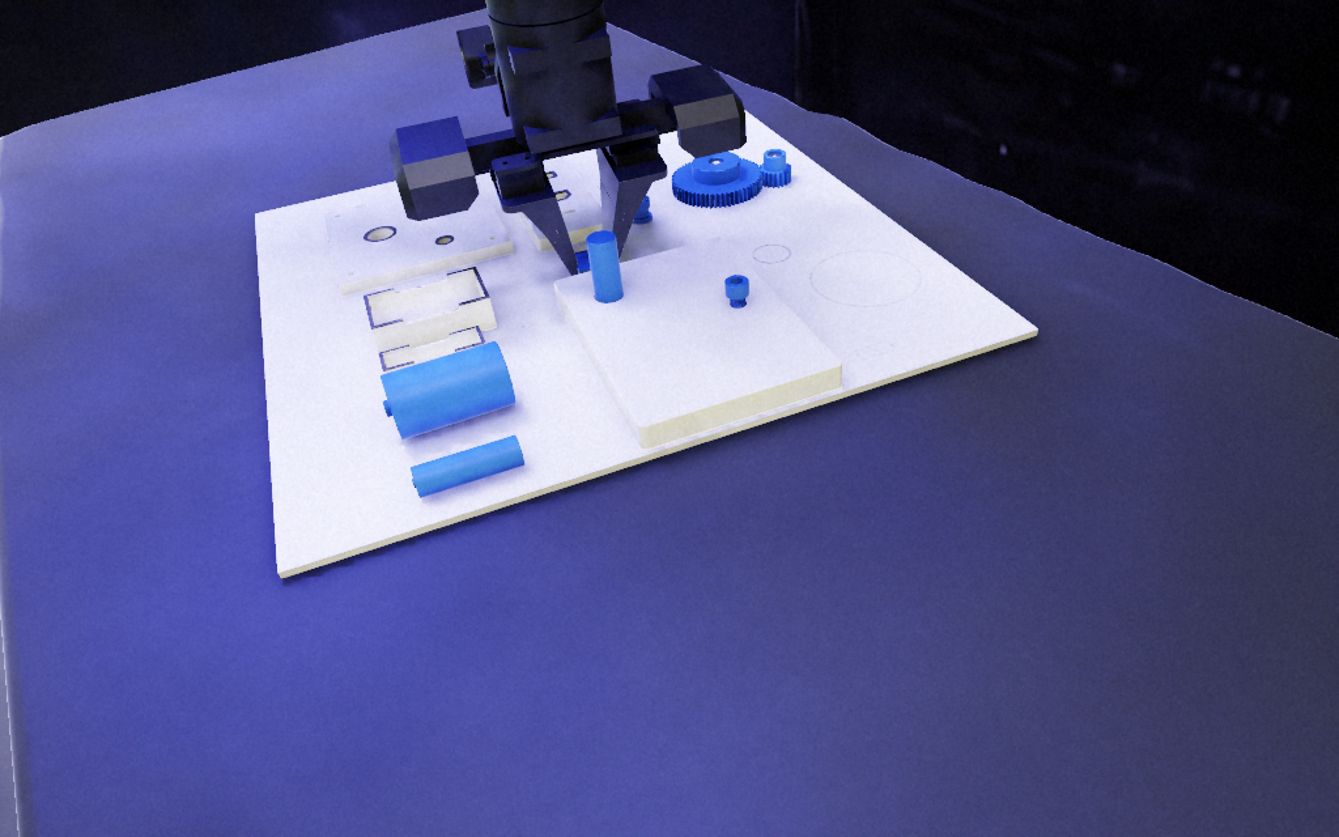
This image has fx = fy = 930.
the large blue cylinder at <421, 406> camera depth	0.437 meters
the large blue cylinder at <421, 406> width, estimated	0.032 meters
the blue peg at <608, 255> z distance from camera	0.494 meters
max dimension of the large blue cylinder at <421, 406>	0.062 meters
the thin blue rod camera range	0.414 meters
